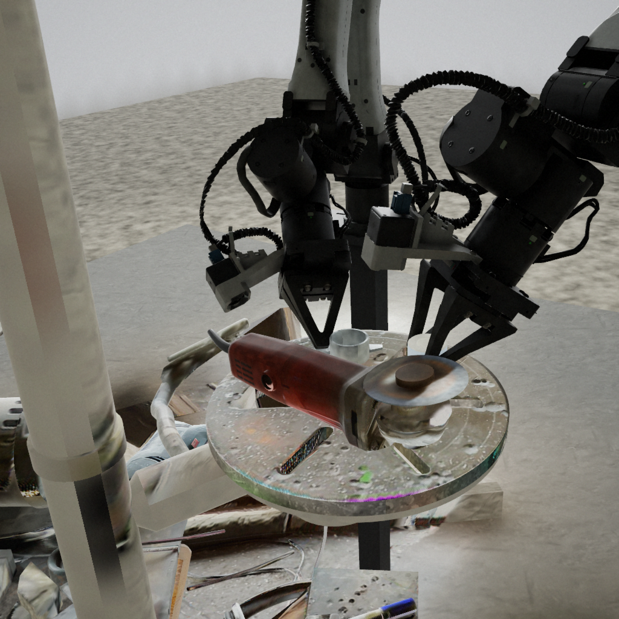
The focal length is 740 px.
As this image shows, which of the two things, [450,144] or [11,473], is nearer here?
[450,144]

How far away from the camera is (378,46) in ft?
3.09

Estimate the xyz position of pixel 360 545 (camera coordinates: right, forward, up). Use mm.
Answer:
(91, 1318, -422)

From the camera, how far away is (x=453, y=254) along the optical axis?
592 millimetres

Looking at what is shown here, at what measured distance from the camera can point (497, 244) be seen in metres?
0.60

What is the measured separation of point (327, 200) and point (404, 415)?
1.044 ft

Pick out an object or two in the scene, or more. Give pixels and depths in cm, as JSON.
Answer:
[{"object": "red angle grinder", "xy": [399, 407], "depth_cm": 57.4}]

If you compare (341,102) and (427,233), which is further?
(341,102)

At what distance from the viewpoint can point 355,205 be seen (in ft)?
3.39

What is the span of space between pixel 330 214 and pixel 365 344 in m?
0.16

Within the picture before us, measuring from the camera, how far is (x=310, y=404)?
2.112 ft

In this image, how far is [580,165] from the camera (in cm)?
60.5

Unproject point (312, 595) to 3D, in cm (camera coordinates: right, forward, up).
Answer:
(0.4, 103.7, -40.3)

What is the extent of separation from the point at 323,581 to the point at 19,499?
44.7cm

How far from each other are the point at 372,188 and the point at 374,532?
2.025 feet

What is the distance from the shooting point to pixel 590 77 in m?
0.58

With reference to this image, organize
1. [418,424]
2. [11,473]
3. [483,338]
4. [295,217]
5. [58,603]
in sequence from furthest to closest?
[11,473] > [58,603] > [295,217] > [483,338] > [418,424]

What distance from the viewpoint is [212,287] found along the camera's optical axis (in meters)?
0.78
